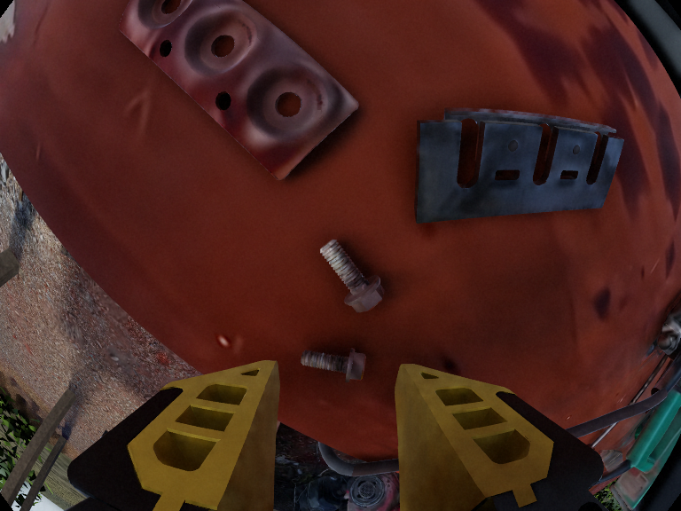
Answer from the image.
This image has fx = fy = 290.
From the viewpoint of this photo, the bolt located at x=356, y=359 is 9 centimetres away.
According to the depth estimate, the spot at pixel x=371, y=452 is 13 centimetres from the camera.
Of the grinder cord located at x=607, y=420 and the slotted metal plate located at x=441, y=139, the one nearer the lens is the slotted metal plate.
